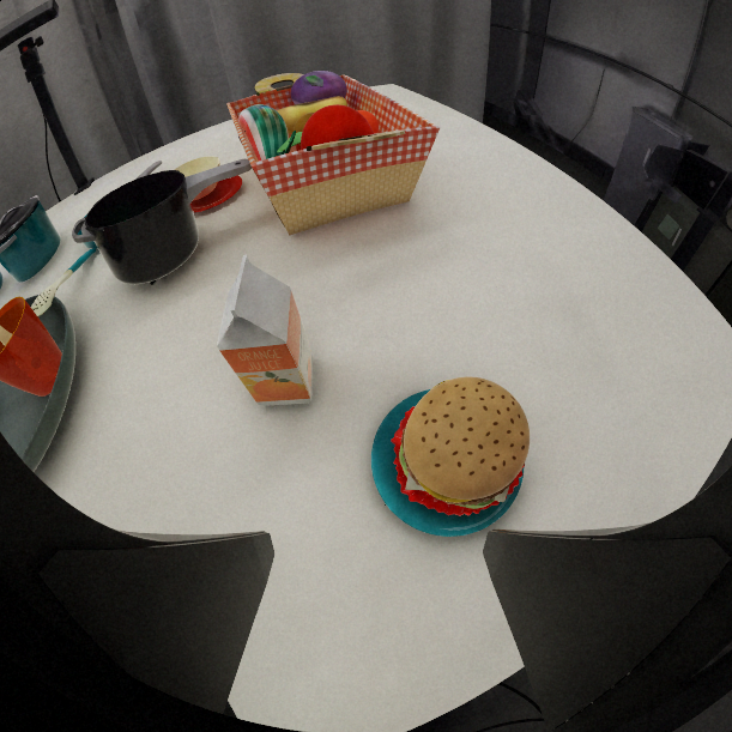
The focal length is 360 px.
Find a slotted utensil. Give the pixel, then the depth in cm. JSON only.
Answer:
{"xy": [49, 291], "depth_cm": 27.6}

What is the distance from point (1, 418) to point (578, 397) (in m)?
0.560

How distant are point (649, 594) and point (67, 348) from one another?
382 mm

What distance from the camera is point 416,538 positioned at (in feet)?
0.650

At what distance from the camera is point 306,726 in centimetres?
13.4

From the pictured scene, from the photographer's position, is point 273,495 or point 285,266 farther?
point 285,266

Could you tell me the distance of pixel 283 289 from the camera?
0.196 m

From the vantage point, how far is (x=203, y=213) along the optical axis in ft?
1.268

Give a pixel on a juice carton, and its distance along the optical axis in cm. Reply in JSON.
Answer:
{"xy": [271, 325], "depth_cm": 17.8}

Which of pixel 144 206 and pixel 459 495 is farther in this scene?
pixel 144 206

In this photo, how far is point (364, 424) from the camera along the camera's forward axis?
0.239 metres

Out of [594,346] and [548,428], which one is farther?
[594,346]

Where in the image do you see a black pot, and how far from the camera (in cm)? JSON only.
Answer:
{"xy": [164, 224], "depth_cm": 27.5}

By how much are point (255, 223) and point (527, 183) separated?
1.151 feet

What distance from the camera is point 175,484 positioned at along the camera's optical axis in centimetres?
21.9

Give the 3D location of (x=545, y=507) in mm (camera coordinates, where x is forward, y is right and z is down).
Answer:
(201, 118, 93)

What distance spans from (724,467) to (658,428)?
54.73 inches

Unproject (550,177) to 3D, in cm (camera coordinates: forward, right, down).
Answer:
(41.0, 26.2, -26.7)

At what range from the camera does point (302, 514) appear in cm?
20.8

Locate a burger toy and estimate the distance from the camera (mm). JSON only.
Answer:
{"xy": [465, 449], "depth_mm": 157}

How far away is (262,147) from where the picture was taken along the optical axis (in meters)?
0.314
